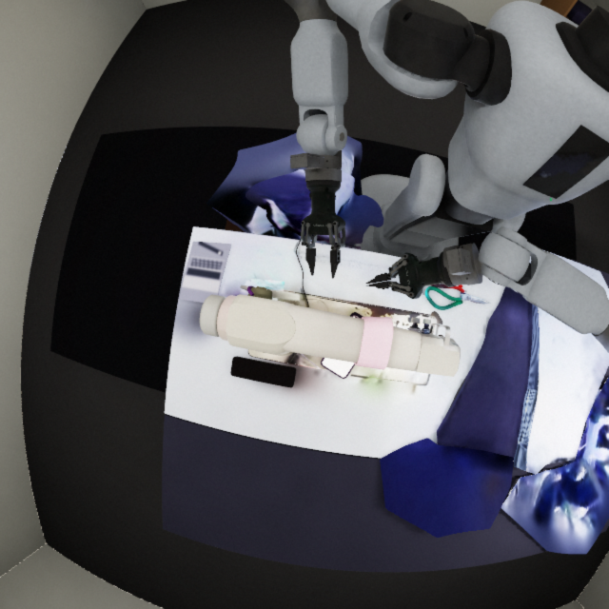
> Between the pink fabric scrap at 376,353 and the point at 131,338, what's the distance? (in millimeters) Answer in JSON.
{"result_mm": 1544}
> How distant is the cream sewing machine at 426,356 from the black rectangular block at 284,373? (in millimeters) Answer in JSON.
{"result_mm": 368}
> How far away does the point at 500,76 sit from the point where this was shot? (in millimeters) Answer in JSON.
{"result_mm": 223}
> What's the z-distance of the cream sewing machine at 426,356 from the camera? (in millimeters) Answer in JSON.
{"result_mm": 505}
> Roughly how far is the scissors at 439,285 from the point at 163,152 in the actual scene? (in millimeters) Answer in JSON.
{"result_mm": 1762}
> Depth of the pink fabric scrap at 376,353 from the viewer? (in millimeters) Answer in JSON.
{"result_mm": 508}
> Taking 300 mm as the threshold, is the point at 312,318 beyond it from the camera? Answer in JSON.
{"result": true}
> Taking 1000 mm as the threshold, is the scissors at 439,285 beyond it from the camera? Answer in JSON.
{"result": false}
